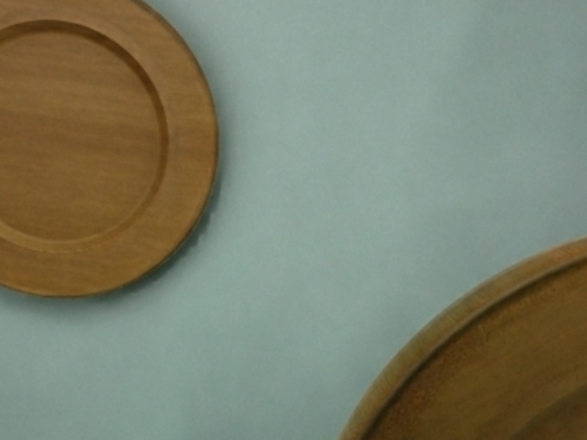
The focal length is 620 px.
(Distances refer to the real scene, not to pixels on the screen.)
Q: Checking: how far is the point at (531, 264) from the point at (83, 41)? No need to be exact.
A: approximately 15 cm
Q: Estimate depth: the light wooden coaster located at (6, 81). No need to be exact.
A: approximately 18 cm
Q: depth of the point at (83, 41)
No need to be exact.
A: approximately 18 cm
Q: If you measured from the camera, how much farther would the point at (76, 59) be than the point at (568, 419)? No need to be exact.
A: approximately 11 cm
